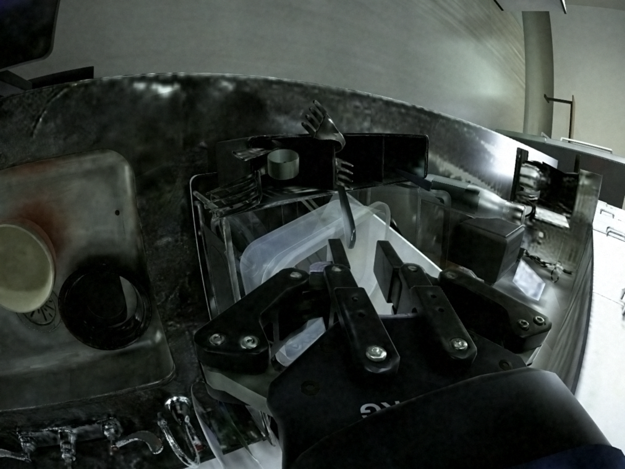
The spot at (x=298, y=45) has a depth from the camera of 46.9 in.
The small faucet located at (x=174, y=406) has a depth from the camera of 15.9 in.
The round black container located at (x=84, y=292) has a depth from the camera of 15.9 in.
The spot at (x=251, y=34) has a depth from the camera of 41.2 in.
